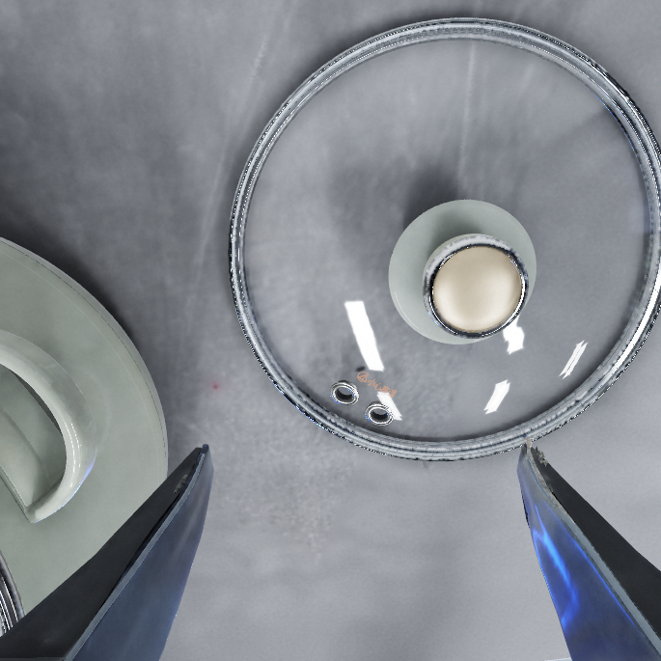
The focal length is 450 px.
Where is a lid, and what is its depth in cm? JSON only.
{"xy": [449, 268], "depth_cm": 18.6}
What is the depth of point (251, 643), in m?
0.324
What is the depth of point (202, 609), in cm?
31.6
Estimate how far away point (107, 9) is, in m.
0.219
